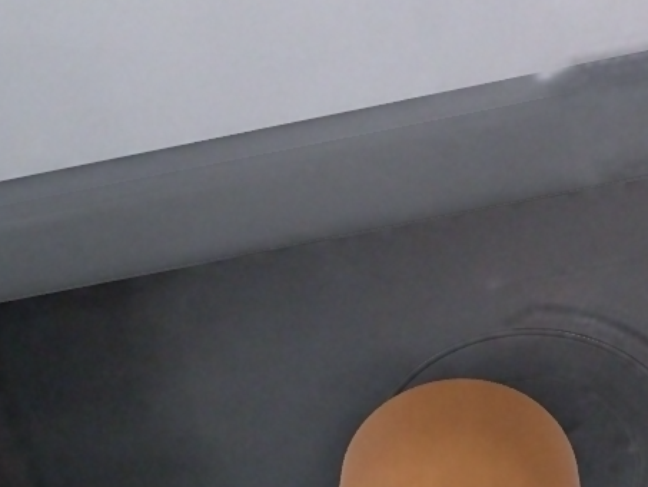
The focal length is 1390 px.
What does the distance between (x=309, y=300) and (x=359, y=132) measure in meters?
0.09

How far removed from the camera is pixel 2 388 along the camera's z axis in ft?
0.81

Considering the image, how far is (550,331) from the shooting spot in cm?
23.2

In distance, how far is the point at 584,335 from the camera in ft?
0.76

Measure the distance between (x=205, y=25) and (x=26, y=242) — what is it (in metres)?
0.03

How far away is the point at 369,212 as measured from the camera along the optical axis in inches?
5.87

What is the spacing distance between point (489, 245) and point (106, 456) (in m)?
0.08

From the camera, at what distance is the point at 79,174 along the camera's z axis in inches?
6.07

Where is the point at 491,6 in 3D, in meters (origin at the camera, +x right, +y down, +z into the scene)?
(0.017, -0.025, 0.142)

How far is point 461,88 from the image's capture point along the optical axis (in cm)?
14.7

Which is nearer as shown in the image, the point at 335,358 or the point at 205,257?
the point at 205,257

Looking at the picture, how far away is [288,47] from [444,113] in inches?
0.70

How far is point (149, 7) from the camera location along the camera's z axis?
0.481 ft

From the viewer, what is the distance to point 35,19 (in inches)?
5.85

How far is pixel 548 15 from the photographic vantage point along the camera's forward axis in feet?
0.47

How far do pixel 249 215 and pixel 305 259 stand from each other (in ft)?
0.27

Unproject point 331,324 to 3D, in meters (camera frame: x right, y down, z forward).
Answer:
(0.001, 0.014, 0.236)

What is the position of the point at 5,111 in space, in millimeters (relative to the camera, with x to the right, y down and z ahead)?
(-34, -14, 154)
